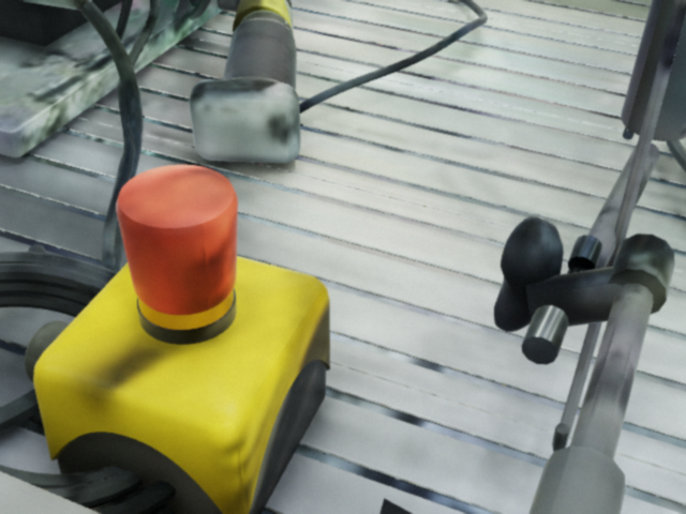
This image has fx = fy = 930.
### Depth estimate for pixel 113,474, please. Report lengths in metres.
The depth is 0.29 m.

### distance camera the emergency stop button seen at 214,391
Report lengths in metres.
Looks like 0.27 m.

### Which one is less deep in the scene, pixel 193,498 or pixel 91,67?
pixel 193,498

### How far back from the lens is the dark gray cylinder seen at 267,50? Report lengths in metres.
Roughly 0.50 m.

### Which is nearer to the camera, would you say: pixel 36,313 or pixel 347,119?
Pixel 36,313, by the look of it.

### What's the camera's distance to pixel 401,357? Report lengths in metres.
Looks like 0.37 m.

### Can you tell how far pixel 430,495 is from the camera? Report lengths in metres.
About 0.31 m from the camera.

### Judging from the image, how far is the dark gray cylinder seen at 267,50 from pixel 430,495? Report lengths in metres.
About 0.27 m.

